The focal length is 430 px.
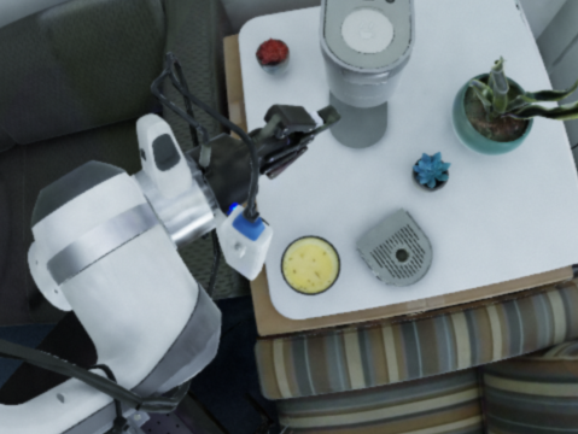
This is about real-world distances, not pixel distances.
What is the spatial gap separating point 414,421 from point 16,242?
1170 millimetres

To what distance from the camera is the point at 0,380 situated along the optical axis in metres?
1.490

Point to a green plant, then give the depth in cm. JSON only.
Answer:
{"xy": [489, 124], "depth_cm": 63.5}

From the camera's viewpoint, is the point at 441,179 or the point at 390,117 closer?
the point at 441,179

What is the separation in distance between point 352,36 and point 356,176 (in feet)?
1.049

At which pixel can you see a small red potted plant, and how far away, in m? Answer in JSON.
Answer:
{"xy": [275, 63], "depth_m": 0.739}

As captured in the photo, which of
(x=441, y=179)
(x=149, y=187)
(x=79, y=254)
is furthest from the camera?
(x=441, y=179)

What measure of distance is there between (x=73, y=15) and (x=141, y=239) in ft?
2.473

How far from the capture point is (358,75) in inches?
18.03

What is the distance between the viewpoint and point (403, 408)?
89.3 centimetres

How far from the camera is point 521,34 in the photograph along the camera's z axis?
745 mm

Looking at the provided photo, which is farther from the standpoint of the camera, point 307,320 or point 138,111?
point 138,111

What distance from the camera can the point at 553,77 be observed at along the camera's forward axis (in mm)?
1262

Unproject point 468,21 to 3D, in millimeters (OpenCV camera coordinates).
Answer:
(362, -403, 762)

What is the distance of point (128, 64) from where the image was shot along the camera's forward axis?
88.2 cm

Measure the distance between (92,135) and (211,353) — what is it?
97.6 centimetres

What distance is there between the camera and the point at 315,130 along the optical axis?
1.515 ft

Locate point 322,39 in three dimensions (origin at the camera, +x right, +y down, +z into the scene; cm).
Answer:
(3.6, -20.3, 46.2)

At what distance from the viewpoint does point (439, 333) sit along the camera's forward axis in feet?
2.400
